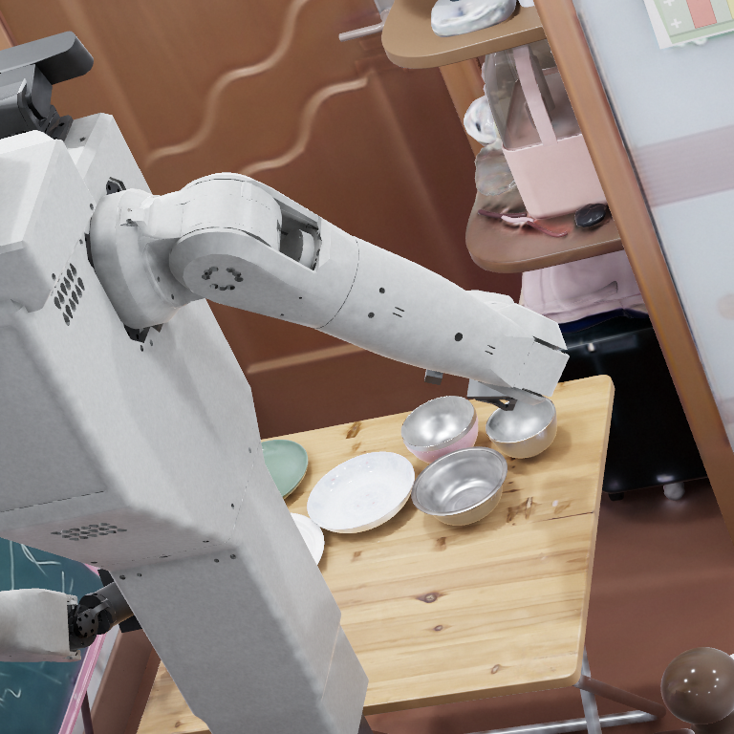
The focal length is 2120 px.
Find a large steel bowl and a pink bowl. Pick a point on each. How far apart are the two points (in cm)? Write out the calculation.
Large steel bowl: pixel (461, 486), depth ≈ 330.3 cm
Pink bowl: pixel (450, 427), depth ≈ 340.3 cm
Difference across the image ≈ 9.0 cm
Depth difference = 340.3 - 330.3 = 10.0 cm
Distance = √(difference across the image² + depth difference²) = √(9.0² + 10.0²) = 13.5 cm
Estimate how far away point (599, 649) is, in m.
3.923
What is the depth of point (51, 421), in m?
2.230
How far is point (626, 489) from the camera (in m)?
4.181
